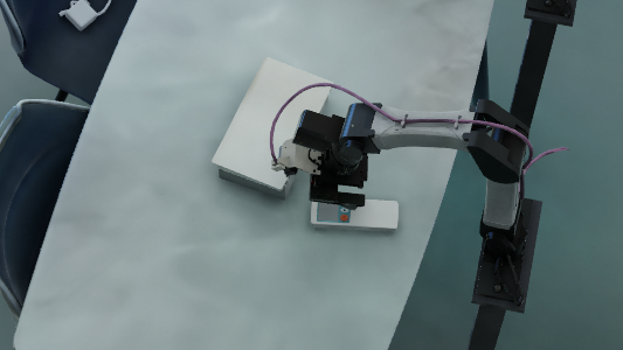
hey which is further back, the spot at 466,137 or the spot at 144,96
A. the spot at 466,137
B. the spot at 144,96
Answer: B
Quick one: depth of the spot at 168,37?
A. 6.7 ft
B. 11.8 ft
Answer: B
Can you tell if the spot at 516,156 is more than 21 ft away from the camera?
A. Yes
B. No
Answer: B
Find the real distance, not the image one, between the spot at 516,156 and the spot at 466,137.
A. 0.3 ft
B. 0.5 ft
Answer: A
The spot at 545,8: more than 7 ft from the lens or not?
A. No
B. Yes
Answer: B
